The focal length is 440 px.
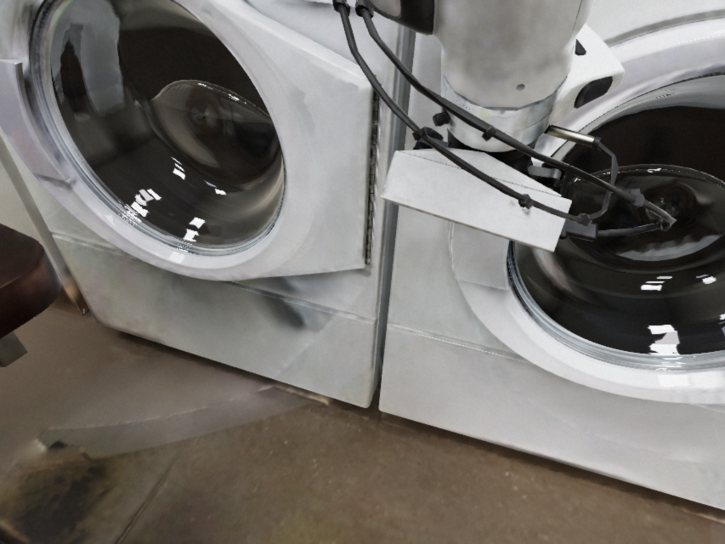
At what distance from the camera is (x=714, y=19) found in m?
0.363

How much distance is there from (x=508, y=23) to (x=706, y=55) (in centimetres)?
25.4

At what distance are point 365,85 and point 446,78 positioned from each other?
20.4 cm

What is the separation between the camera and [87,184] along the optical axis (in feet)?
2.481

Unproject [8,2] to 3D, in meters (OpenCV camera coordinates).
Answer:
(-0.435, -0.332, 0.564)

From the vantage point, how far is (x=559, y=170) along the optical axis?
1.253ft

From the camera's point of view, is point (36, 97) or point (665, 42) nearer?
point (665, 42)

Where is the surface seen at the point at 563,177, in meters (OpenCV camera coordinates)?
(0.178, -0.084, 0.379)

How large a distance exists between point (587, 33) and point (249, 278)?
0.564 m

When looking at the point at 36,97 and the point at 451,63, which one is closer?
the point at 451,63

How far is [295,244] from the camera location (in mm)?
642

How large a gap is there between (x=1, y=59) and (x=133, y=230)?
0.284 meters

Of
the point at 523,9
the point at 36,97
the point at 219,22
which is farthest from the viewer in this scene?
the point at 36,97

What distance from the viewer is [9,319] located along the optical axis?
0.519 feet

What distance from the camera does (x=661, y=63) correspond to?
14.36 inches

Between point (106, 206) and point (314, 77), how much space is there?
487 mm

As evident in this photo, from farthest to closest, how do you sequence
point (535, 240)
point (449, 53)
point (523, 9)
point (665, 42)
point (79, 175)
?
point (79, 175) → point (665, 42) → point (535, 240) → point (449, 53) → point (523, 9)

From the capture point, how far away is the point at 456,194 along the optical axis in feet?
1.043

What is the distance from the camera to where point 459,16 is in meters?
0.238

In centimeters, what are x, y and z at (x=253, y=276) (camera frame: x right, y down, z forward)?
(-17.3, 0.7, 71.4)

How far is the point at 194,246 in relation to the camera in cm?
78.0

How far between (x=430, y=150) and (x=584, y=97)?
117mm

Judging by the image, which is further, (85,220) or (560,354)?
(85,220)
